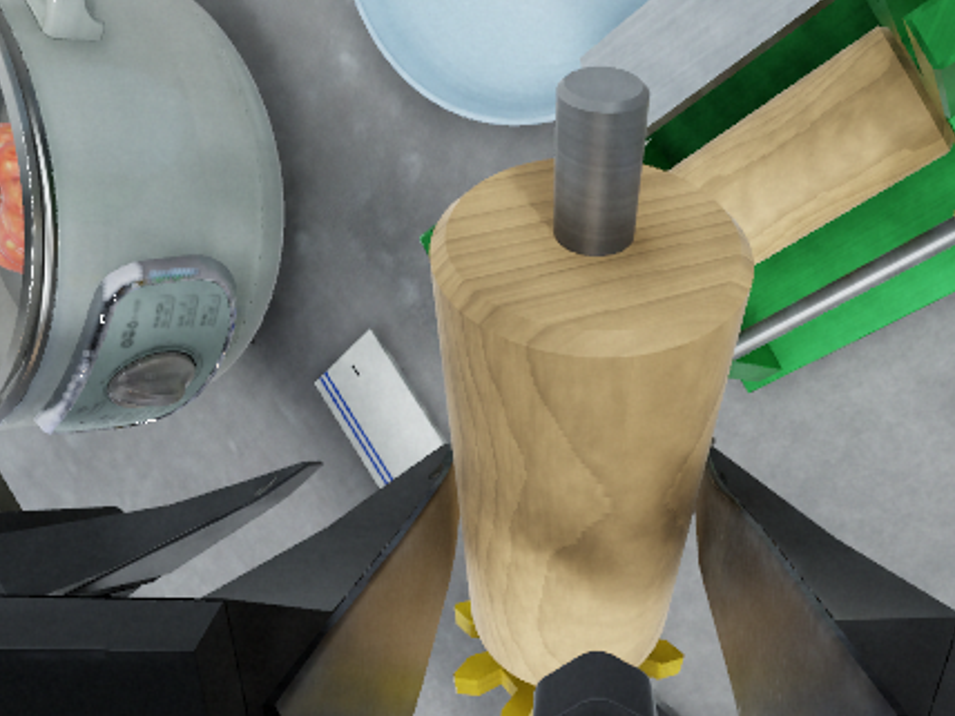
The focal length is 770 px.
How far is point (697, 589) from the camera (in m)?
0.359
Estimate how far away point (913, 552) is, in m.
0.312
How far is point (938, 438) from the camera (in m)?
0.301
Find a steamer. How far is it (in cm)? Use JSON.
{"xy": [181, 172], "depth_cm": 34.9}
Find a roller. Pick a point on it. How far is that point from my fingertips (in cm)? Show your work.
Where the fingertips would meet: at (578, 470), depth ≈ 13.7 cm
Roller: at (587, 404), depth ≈ 8.6 cm
Forward = object depth - fingertip depth = 8.6 - 13.7 = -5.1 cm
Right of the fingertips ≈ 0.2 cm
Down from the fingertips ≈ -1.4 cm
Distance = √(forward² + right² + down²) = √((-5.1)² + 0.2² + (-1.4)²) = 5.3 cm
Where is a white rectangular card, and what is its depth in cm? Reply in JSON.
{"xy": [393, 429], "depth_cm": 41.8}
